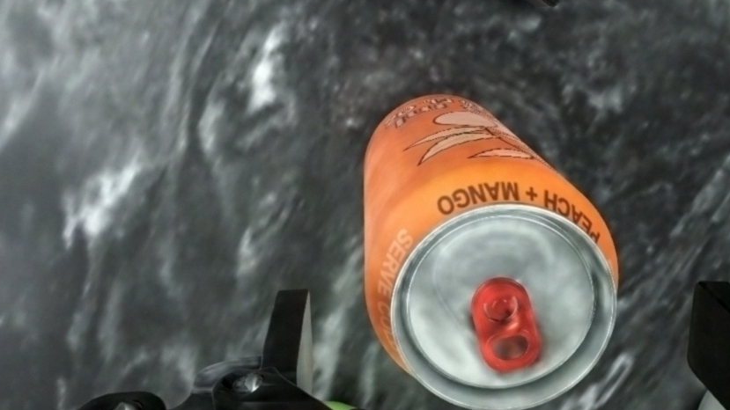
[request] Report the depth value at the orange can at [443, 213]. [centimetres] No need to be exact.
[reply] 16 cm
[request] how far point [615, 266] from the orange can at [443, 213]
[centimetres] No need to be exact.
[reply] 5 cm
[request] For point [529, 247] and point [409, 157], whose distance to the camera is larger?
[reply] point [409, 157]
